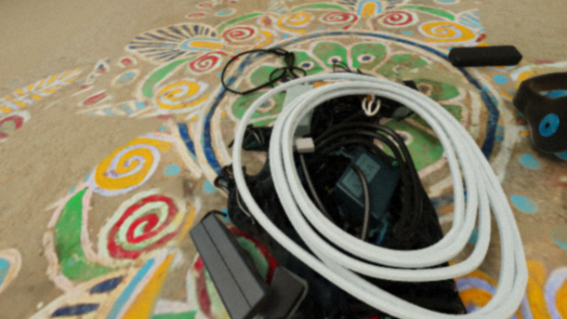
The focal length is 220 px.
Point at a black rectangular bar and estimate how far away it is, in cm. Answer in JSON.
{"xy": [484, 53], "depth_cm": 36.0}
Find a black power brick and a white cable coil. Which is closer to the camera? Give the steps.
Black power brick: pixel (224, 260), depth: about 16.7 cm
White cable coil: pixel (338, 272), depth: about 13.9 cm
Compare the depths: 13.9 < 16.7
Closer to the camera: white cable coil
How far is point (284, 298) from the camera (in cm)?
15.9
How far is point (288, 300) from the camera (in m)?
0.157
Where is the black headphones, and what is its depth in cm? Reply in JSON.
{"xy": [565, 134], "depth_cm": 21.8}
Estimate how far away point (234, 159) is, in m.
0.184
